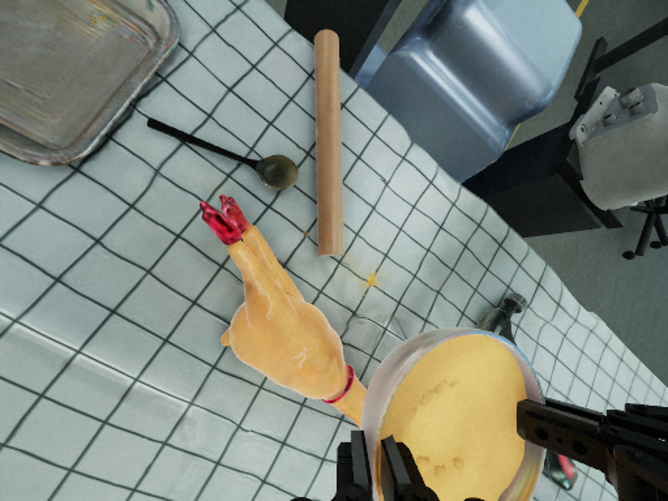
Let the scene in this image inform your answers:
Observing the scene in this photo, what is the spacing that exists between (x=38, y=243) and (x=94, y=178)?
6.4 centimetres

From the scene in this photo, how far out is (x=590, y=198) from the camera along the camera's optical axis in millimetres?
429

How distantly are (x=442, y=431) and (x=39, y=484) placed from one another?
0.289m

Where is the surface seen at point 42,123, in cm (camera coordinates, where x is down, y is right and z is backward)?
(-10.0, -23.0, -21.1)

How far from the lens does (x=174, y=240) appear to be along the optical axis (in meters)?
0.238

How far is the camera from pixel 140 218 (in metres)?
0.230

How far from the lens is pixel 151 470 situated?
0.219 meters

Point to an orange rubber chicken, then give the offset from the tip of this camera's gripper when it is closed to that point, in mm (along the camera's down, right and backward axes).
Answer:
(279, 315), offset (-55, -58, -63)

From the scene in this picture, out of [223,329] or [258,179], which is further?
[258,179]

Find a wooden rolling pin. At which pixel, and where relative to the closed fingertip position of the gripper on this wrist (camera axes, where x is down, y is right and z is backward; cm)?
(332, 105), offset (-25.1, -2.1, -14.5)

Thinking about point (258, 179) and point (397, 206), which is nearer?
point (258, 179)

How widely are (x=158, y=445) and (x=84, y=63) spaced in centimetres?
32.4

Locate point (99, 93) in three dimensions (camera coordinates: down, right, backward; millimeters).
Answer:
(-133, -198, -226)

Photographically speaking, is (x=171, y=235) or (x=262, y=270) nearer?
(x=262, y=270)

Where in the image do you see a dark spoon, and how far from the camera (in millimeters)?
[285, 176], 272 millimeters

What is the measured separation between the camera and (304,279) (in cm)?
27.5

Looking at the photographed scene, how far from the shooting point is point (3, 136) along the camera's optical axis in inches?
7.54

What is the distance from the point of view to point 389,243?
1.027 ft

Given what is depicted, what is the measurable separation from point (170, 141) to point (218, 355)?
19.9cm

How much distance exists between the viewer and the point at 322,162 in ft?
0.891
